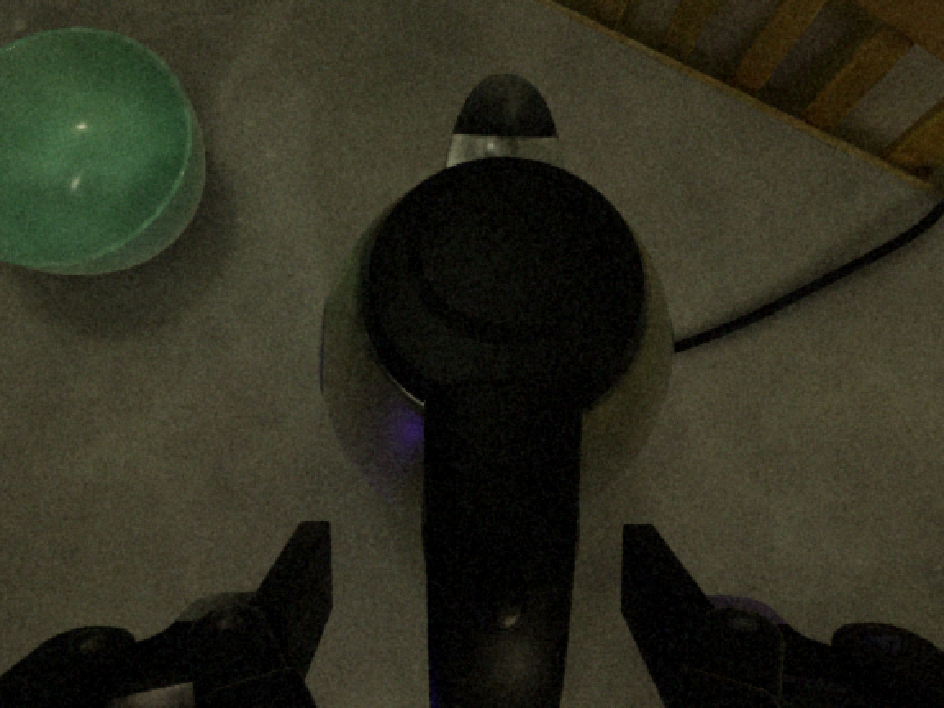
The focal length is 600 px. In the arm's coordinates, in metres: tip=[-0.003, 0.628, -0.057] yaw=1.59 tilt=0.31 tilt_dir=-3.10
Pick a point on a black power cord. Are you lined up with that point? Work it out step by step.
Black power cord: at (943, 205)
Spot straight below the gripper: (474, 554)
Error right in the picture ≈ 0.310 m
Error up in the picture ≈ 0.189 m
Picture right, in the arm's axes = (cos(yaw), sin(yaw)) = (cos(1.59), sin(1.59)) = (-0.019, 1.000)
Picture up, in the arm's axes = (-sin(yaw), cos(yaw)) = (-1.000, -0.019)
Move = error right × picture right + error up × picture up = 0.310 × (-0.019, 1.000) + 0.189 × (-1.000, -0.019) = (-0.195, 0.306) m
Goal = tip + move = (-0.003, 0.628) + (-0.195, 0.306) = (-0.198, 0.934) m
Length of the move = √((-0.195)² + 0.306²) = 0.363 m
Lined up (within 0.02 m)? 0.363 ≥ 0.02, so no
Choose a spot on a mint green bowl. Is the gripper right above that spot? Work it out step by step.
Mint green bowl: at (87, 187)
Spot straight below the gripper: (474, 554)
Error right in the picture ≈ -0.257 m
Error up in the picture ≈ 0.211 m
Picture right, in the arm's axes = (cos(yaw), sin(yaw)) = (cos(1.59), sin(1.59)) = (-0.019, 1.000)
Picture up, in the arm's axes = (-sin(yaw), cos(yaw)) = (-1.000, -0.019)
Move = error right × picture right + error up × picture up = -0.257 × (-0.019, 1.000) + 0.211 × (-1.000, -0.019) = (-0.206, -0.261) m
Goal = tip + move = (-0.003, 0.628) + (-0.206, -0.261) = (-0.209, 0.367) m
Length of the move = √((-0.206)² + (-0.261)²) = 0.333 m
Lined up (within 0.02 m)? 0.333 ≥ 0.02, so no
